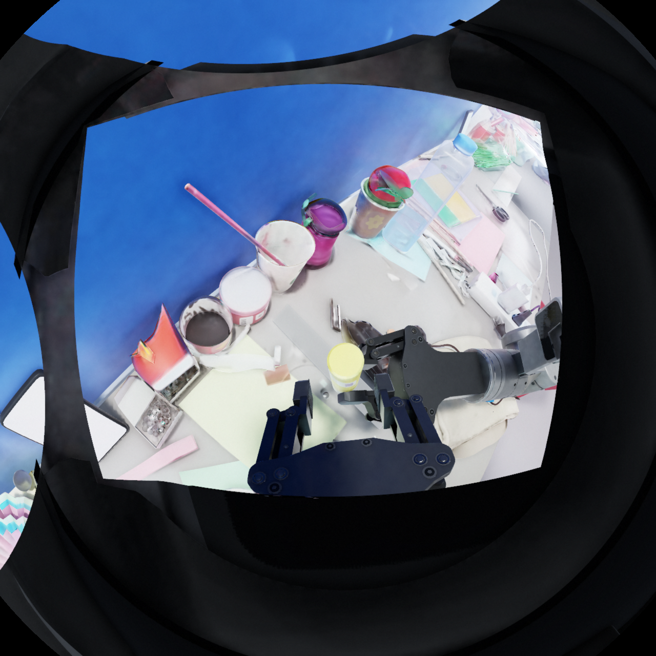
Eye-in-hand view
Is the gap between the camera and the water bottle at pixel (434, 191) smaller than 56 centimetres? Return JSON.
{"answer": true}
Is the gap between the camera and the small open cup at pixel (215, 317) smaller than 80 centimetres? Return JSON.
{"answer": true}
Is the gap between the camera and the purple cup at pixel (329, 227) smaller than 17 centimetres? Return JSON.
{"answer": false}
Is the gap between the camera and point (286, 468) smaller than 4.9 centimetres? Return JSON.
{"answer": false}
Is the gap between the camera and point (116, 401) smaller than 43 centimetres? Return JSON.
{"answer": true}
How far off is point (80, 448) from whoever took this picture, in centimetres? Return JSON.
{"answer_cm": 1}
